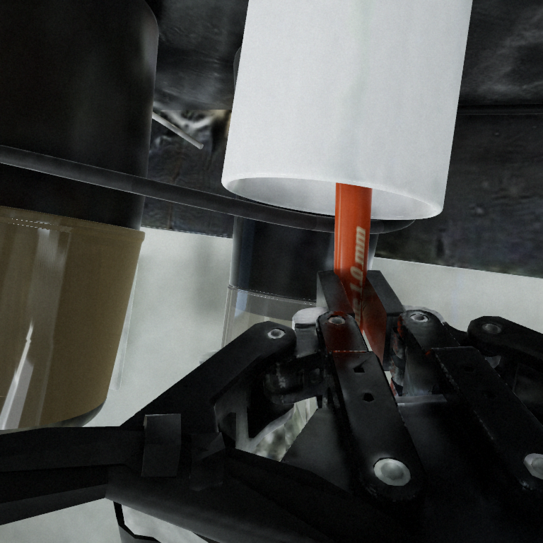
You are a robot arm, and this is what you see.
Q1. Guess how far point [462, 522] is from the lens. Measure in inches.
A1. 2.8 inches

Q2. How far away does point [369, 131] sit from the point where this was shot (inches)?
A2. 4.8 inches

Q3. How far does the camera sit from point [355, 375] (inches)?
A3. 3.8 inches

